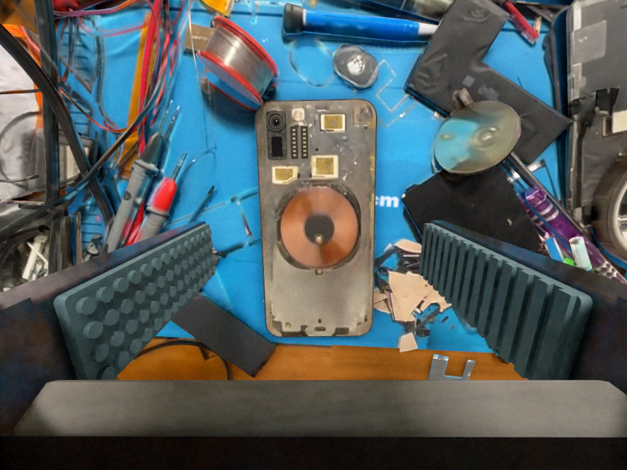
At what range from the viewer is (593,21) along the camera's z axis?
0.431ft

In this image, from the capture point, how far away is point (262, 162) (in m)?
0.15

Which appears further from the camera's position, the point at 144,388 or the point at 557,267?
the point at 557,267

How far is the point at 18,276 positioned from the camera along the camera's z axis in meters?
0.17

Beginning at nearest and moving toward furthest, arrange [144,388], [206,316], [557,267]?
[144,388] < [557,267] < [206,316]

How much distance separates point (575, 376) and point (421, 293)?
0.13m

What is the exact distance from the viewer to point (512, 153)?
15.0cm

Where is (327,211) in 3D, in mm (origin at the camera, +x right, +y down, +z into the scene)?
(9, -15, 153)

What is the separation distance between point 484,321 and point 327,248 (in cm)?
10.1

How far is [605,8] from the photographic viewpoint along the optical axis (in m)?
0.13

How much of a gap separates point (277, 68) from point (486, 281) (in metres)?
0.14

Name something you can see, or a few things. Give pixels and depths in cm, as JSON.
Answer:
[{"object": "phone back housing", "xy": [304, 258], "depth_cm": 15.8}, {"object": "clear suction cup", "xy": [474, 142], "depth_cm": 13.9}, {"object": "small whitish cylinder", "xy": [580, 259], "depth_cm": 14.5}, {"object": "grey test probe", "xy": [163, 205], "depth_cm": 15.2}, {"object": "blue screwdriver", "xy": [335, 24], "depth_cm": 13.5}, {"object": "solder wire spool", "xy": [239, 57], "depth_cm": 11.9}]

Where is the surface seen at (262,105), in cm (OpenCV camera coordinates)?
(-3.0, -7.7, 14.4)

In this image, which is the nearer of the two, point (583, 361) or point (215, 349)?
point (583, 361)

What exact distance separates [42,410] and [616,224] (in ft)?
0.80

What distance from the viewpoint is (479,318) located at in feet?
0.21

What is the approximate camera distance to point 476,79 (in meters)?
0.14

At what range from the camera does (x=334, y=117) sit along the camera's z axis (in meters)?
0.14
